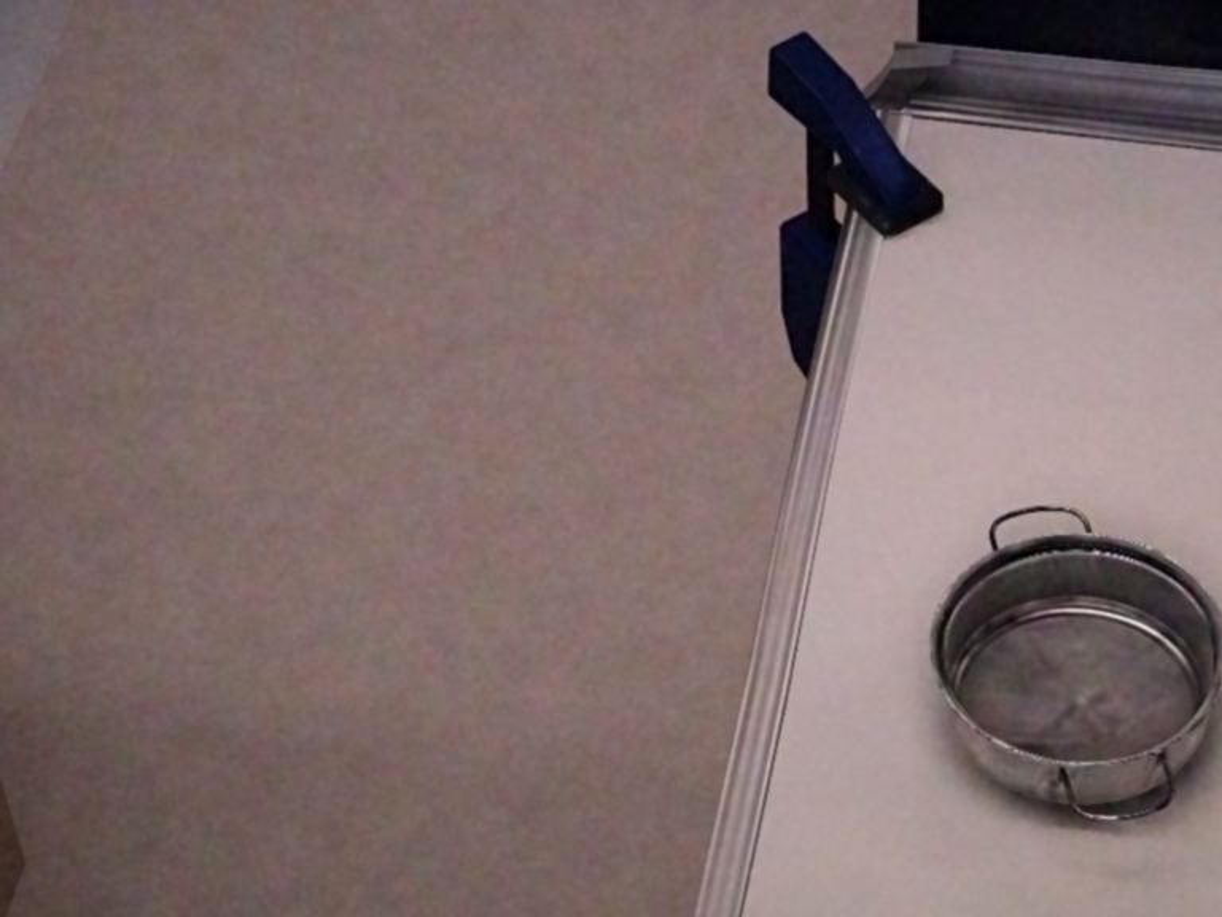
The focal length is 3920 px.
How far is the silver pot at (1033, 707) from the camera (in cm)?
133.8
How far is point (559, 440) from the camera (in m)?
2.383
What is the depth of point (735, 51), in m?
2.621
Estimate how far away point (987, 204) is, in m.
1.459
